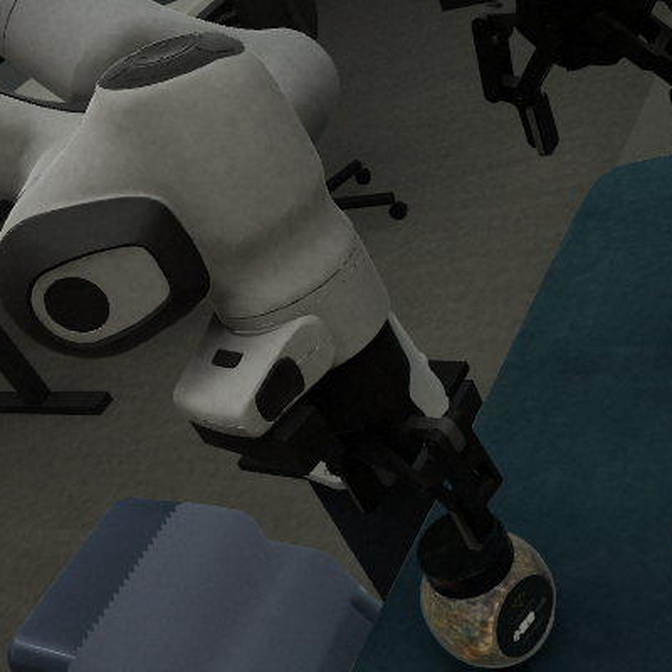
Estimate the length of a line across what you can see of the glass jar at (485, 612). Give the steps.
Physical span: about 9.3 cm
Edge pixels: (436, 638), (552, 577)
Apparent span = sqrt((552 - 436)^2 + (638 - 577)^2) = 131 px
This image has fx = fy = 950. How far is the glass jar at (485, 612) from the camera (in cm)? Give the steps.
Distance from the camera = focal length * physical span / apparent span = 950 * 9.3 / 131 = 67.4 cm
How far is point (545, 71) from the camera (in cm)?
59.0
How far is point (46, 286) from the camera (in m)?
0.460
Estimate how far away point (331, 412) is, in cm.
52.4
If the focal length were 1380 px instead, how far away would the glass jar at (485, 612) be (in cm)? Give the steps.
Distance from the camera = focal length * physical span / apparent span = 1380 * 9.3 / 131 = 98.0 cm
